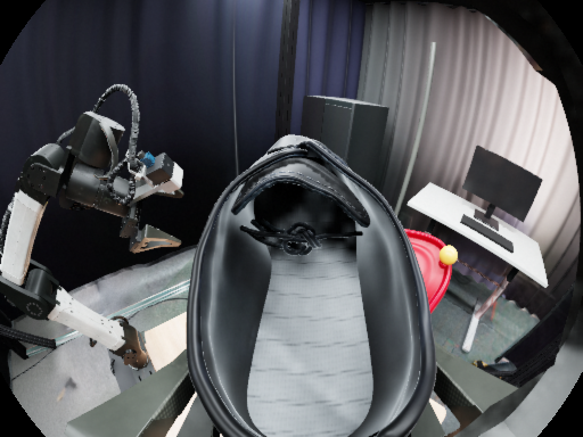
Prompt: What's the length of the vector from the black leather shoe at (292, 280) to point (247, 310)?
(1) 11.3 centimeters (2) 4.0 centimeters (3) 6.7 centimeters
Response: 2

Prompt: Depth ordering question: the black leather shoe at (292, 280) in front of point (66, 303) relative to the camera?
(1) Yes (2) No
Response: 1

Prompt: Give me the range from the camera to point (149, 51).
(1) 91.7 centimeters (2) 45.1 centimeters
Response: 1

